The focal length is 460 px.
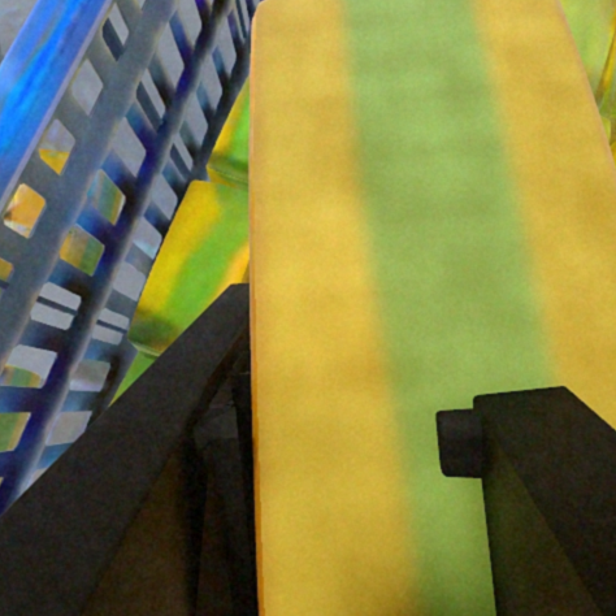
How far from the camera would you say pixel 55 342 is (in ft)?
0.600

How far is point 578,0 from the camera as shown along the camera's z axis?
0.197 meters

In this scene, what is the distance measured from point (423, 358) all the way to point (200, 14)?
0.801 ft

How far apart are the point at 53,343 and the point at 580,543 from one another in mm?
196

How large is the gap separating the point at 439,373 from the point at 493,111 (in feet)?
0.084

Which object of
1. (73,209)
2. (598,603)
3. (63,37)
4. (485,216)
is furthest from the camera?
(73,209)

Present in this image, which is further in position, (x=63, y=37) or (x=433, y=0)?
(x=63, y=37)

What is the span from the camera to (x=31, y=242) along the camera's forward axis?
15.7 cm

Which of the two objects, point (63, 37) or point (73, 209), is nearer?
point (63, 37)

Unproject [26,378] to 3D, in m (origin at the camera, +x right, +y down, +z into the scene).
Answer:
(-0.149, 0.038, 0.247)

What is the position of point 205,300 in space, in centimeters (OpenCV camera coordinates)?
(-3.9, -0.3, 17.4)

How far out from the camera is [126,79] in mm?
181

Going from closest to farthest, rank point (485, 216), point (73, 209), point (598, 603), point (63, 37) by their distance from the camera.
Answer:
1. point (598, 603)
2. point (485, 216)
3. point (63, 37)
4. point (73, 209)

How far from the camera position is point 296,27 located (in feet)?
0.153

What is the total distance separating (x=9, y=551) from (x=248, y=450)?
0.021m

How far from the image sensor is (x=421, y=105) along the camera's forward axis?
4.3cm

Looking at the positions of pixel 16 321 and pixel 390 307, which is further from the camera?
pixel 16 321

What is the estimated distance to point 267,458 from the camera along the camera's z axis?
3.6 cm

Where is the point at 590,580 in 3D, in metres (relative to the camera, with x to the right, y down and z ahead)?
(0.012, 0.012, 0.020)

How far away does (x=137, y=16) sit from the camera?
176 millimetres

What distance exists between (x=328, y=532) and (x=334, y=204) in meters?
0.027

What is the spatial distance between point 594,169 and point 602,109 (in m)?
0.199

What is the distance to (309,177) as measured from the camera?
0.135 ft
